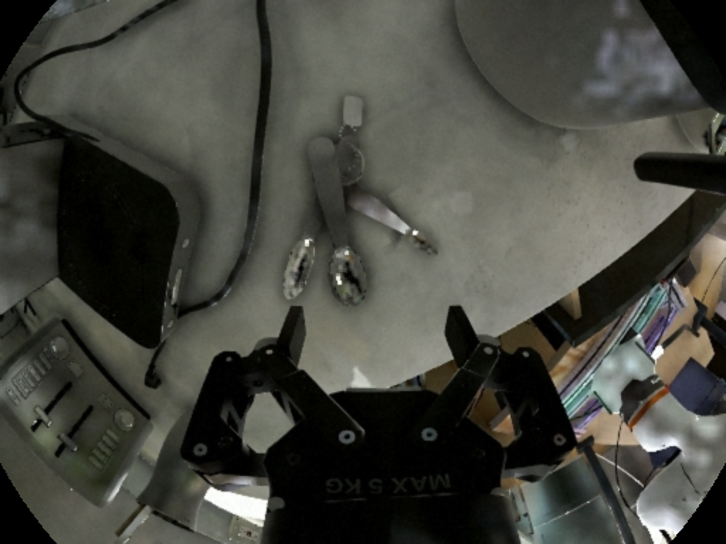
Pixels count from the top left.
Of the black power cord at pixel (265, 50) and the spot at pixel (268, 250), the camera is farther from the spot at pixel (268, 250).
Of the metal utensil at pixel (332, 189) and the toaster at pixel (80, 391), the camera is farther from the toaster.
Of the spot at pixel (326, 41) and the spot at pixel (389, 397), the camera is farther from the spot at pixel (326, 41).
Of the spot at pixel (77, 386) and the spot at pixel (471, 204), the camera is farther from the spot at pixel (77, 386).
